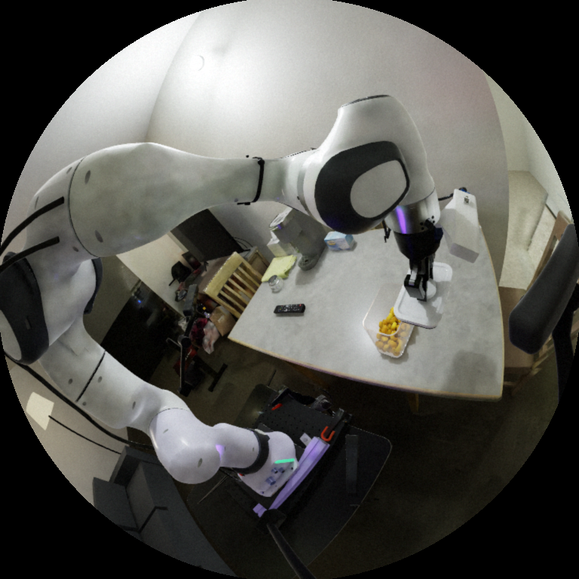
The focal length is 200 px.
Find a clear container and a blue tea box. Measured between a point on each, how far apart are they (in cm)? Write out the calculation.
Clear container: pixel (384, 297), depth ≈ 54.7 cm
Blue tea box: pixel (335, 242), depth ≈ 98.3 cm
Difference across the image ≈ 26.5 cm
Depth difference = 98.3 − 54.7 = 43.6 cm
Straight-line distance = √(difference across the image² + depth difference²) = √(26.5² + 43.6²) = 51.0 cm
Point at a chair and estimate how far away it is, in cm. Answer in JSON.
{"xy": [214, 283], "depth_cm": 145.0}
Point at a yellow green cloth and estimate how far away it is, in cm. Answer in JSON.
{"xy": [281, 264], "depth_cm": 121.6}
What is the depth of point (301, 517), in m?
0.311
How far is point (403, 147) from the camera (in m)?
0.147
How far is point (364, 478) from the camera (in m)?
0.339
